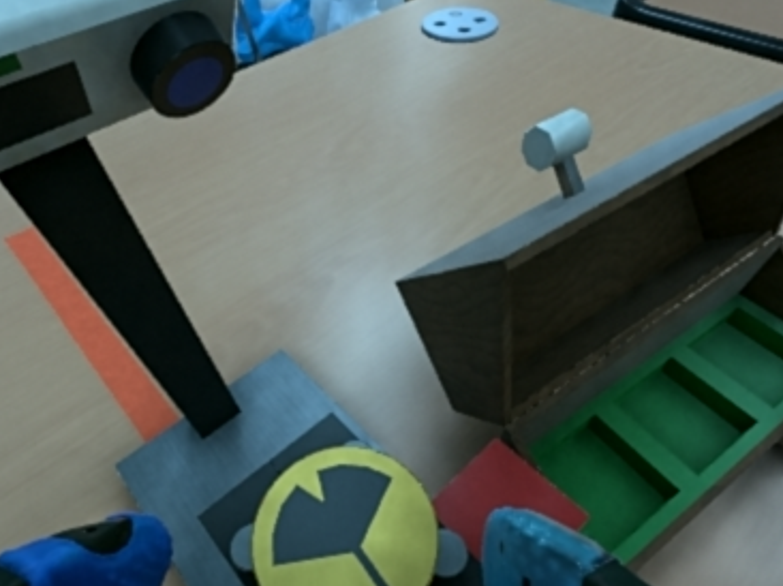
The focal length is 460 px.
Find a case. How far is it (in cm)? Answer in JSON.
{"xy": [734, 373], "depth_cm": 23.1}
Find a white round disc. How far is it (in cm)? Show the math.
Pixel: (433, 24)
Opposite edges: (421, 25), (497, 25)
Apparent span = 497 − 421 = 76 px
Actual span ≈ 8.1 cm
Distance = focal length × actual span ÷ apparent span = 460 × 8.1 ÷ 76 = 49.0 cm
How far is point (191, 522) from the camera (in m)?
0.20
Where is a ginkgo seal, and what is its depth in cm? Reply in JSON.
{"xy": [345, 518], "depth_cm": 10.0}
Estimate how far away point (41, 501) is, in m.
0.22
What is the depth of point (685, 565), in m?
0.19
